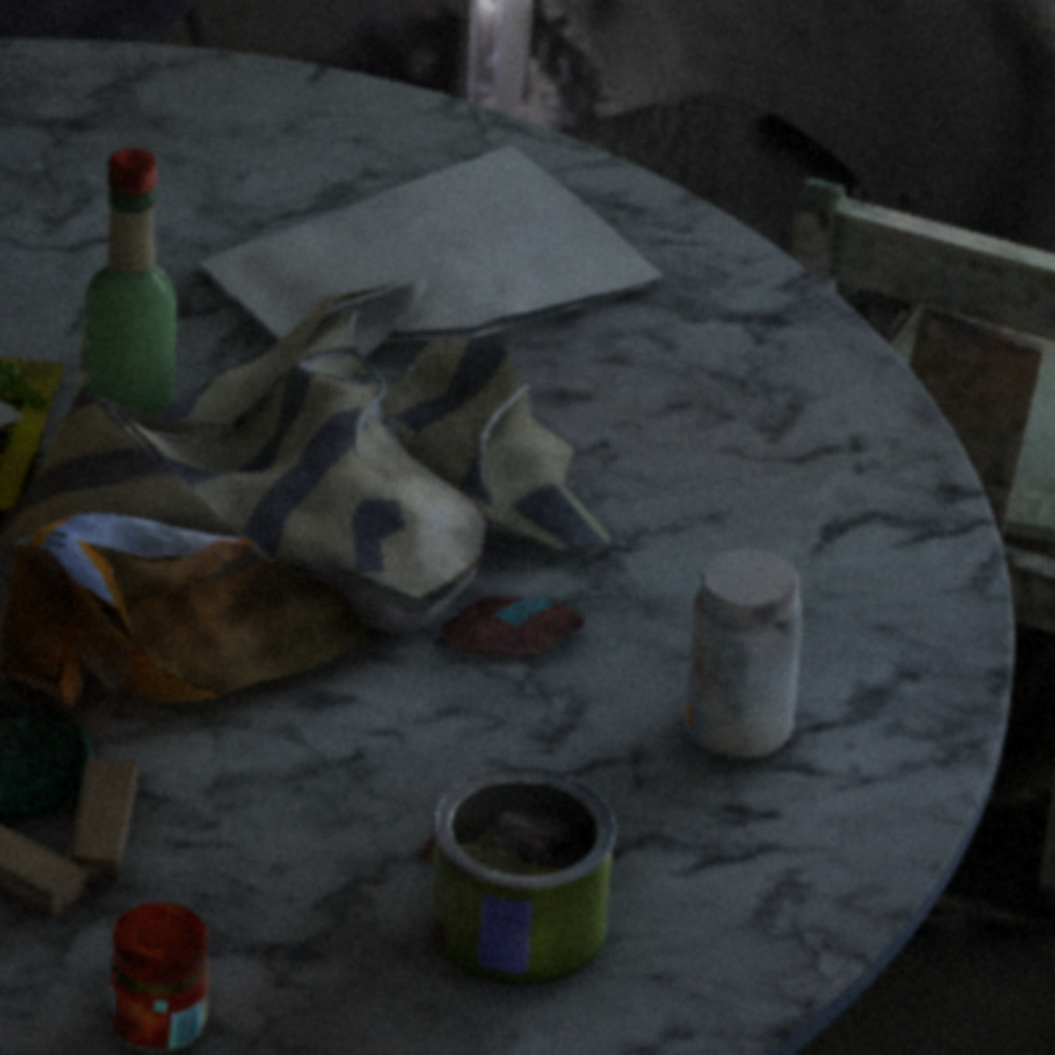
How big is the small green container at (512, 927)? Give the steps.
Real span ≈ 10.6 cm
Edges: (518, 985), (525, 765)
Apparent span = √((525 - 518)² + (985 - 765)²) = 220 px
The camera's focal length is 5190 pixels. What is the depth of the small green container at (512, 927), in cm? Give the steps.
Distance from the camera = focal length · real span / apparent span = 5190 · 10.6 / 220 = 250.1 cm
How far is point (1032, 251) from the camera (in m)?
3.378
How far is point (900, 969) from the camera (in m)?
3.559
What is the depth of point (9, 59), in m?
3.137
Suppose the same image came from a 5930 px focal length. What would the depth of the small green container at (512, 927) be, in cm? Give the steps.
Distance from the camera = focal length · real span / apparent span = 5930 · 10.6 / 220 = 285.7 cm
